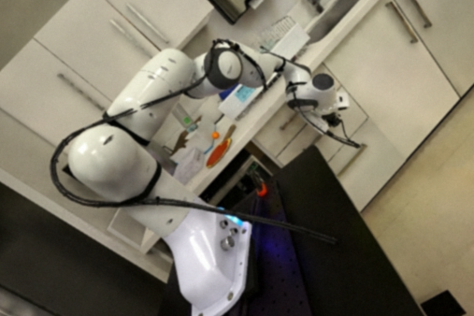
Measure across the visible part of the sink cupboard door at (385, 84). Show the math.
Actual span ≈ 45.0 cm
Opposite edges: (359, 107), (426, 49)
Apparent span = √((426 - 359)² + (107 - 49)²) = 89 px
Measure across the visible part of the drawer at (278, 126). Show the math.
Actual span ≈ 14.6 cm
Opposite edges: (269, 118), (292, 139)
Apparent span = √((292 - 269)² + (139 - 118)²) = 31 px
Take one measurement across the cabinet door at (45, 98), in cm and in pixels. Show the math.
Actual span ≈ 33.3 cm
Opposite edges: (25, 124), (70, 68)
Apparent span = √((70 - 25)² + (124 - 68)²) = 72 px
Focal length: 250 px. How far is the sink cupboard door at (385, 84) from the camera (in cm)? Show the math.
Depth = focal length × actual span / apparent span = 250 × 45.0 / 89 = 126.4 cm
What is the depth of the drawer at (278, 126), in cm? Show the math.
Depth = focal length × actual span / apparent span = 250 × 14.6 / 31 = 117.7 cm
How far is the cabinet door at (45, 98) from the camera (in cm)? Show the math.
Depth = focal length × actual span / apparent span = 250 × 33.3 / 72 = 115.6 cm
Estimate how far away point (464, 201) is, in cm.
107.1
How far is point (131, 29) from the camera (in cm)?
117.7
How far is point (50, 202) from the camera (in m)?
0.92
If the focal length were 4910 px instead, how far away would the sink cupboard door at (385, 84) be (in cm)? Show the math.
Depth = focal length × actual span / apparent span = 4910 × 45.0 / 89 = 2482.6 cm
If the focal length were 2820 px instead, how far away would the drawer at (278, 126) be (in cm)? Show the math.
Depth = focal length × actual span / apparent span = 2820 × 14.6 / 31 = 1328.1 cm
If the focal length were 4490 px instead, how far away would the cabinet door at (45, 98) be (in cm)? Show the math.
Depth = focal length × actual span / apparent span = 4490 × 33.3 / 72 = 2076.6 cm
